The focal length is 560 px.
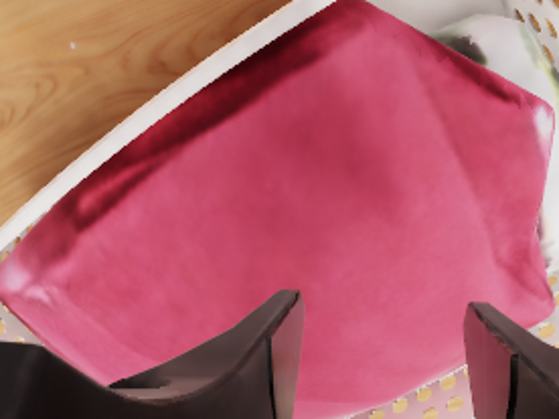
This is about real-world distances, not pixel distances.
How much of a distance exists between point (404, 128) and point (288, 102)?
37mm

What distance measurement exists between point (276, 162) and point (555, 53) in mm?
133

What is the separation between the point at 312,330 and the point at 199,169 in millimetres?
69

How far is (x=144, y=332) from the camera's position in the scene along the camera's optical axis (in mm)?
212

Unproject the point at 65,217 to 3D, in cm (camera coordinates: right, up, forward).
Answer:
(-8.4, -0.2, 20.9)

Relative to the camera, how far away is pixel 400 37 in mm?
167

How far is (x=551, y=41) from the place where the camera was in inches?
8.11

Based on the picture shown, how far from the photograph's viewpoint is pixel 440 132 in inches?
6.73

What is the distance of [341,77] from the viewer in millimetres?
169

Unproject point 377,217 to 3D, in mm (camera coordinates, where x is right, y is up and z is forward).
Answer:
(32, -3, 177)

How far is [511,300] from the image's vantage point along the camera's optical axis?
0.695ft

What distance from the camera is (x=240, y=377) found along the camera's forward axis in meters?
0.087

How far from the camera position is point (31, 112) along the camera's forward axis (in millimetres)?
263

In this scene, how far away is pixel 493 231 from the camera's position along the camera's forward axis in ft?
0.615

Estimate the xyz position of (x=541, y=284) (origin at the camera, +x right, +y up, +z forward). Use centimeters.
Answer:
(10.9, -3.1, 21.2)
